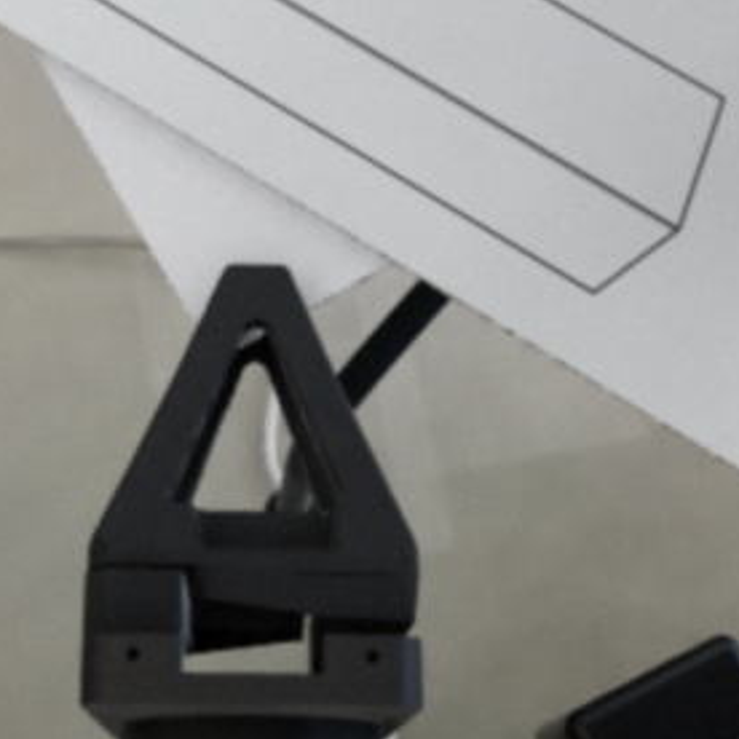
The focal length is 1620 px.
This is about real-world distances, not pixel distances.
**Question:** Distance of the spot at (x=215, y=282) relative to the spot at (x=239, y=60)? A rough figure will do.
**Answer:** A straight line from the spot at (x=239, y=60) to the spot at (x=215, y=282) would be 6 centimeters long.

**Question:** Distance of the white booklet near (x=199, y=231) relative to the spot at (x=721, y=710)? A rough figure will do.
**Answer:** A straight line from the spot at (x=721, y=710) to the white booklet near (x=199, y=231) would be 16 centimeters long.

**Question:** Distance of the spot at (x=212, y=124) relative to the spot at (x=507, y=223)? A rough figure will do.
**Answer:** A straight line from the spot at (x=507, y=223) to the spot at (x=212, y=124) would be 7 centimeters long.

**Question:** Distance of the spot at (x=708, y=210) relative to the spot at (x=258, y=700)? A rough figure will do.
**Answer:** A straight line from the spot at (x=258, y=700) to the spot at (x=708, y=210) would be 17 centimeters long.

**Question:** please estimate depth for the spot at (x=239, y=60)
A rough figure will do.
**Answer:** The camera depth at the spot at (x=239, y=60) is 39 centimeters.

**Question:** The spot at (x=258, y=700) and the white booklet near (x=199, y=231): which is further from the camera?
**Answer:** Of the spot at (x=258, y=700) and the white booklet near (x=199, y=231), the more remote from the camera is the white booklet near (x=199, y=231).

